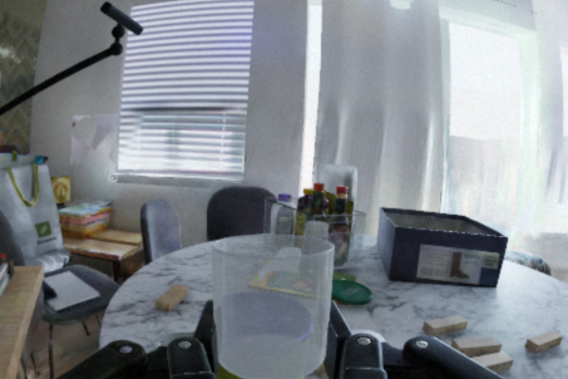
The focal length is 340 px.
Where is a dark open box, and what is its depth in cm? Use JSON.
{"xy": [421, 237], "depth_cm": 63.4}
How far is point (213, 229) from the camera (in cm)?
191.1
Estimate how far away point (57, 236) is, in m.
1.515
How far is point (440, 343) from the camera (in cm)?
9.1
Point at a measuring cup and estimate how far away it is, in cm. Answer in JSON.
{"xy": [296, 276], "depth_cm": 10.4}
